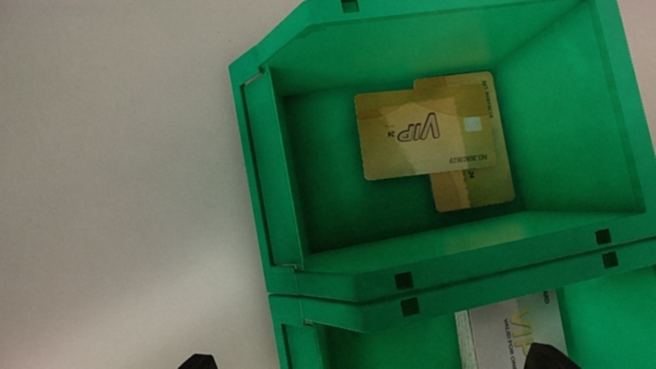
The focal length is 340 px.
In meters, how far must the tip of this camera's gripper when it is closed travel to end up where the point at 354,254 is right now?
0.083

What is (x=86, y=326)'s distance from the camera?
0.612 ft

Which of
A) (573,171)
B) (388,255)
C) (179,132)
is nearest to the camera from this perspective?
(388,255)

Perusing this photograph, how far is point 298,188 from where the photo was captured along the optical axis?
0.203m

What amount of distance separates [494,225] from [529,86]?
8.5 cm

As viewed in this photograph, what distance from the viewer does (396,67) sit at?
19.6cm

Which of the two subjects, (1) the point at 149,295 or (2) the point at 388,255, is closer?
(2) the point at 388,255

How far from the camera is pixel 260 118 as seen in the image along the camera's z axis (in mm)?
169

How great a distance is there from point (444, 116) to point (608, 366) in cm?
16.2

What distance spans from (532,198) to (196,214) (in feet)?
0.679

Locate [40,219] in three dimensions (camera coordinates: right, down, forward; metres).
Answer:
(-0.161, 0.020, 0.188)

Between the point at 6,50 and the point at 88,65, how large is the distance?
1.76 inches

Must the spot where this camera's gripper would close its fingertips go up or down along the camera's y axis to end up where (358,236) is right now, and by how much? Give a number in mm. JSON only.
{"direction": "up", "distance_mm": 20}

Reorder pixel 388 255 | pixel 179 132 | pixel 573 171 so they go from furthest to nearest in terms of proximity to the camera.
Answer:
pixel 179 132
pixel 573 171
pixel 388 255

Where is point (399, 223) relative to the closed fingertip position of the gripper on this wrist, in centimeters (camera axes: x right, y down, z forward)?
(3.6, -2.7, 11.6)

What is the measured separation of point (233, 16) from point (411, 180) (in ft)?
0.500

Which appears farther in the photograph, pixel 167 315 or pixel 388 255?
pixel 167 315

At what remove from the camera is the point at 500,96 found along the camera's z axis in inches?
8.84

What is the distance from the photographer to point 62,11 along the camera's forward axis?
7.86 inches

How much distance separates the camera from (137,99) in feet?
0.657

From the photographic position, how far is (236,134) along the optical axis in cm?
20.5

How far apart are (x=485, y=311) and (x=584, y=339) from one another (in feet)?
0.199

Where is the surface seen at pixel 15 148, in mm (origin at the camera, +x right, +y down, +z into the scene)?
(-177, -21, 190)

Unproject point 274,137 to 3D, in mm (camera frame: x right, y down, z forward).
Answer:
(-26, -23, 163)

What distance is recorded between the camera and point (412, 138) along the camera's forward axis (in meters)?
0.208

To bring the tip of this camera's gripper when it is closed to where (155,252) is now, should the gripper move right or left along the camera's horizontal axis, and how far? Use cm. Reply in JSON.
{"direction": "left", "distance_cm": 10.8}
